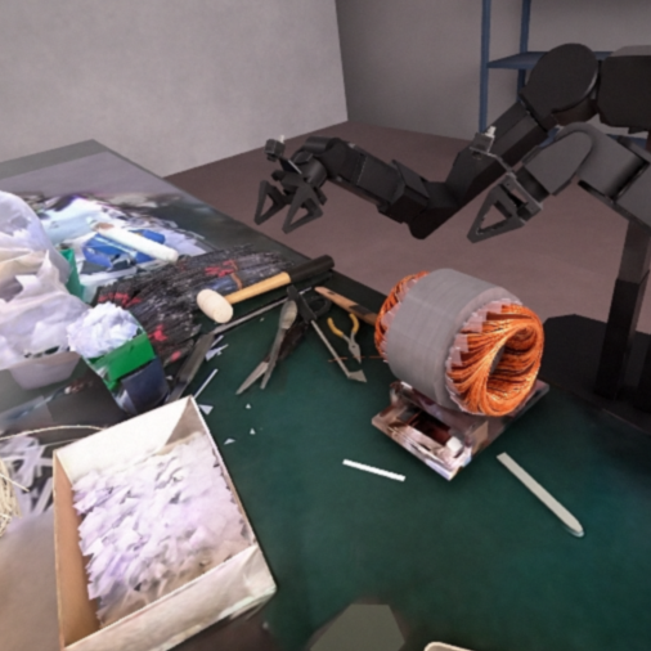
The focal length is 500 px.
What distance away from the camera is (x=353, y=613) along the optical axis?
471mm

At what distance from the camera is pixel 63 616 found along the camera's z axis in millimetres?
430

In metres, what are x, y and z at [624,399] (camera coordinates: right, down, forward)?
(0.777, 0.190, 1.301)

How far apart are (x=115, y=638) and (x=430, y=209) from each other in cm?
91.6

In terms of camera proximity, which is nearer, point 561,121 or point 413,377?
point 413,377

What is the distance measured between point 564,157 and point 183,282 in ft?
2.298

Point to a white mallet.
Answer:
(206, 304)

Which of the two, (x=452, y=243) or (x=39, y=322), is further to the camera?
(x=452, y=243)

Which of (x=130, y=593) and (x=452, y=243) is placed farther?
(x=452, y=243)

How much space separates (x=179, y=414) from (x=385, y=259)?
2132mm

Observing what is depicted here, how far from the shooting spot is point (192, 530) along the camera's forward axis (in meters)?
0.549

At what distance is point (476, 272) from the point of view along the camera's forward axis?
2.420 meters

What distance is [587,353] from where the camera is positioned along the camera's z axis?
146.5cm

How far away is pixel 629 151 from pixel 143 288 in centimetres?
88.0

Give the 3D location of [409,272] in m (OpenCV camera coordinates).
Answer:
(0.424, -0.272, 2.508)

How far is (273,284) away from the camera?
956 millimetres

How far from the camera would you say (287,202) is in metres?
0.953

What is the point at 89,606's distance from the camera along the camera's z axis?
0.487m

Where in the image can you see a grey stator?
(443, 344)

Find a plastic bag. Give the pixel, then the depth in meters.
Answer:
(13, 301), 0.684 meters
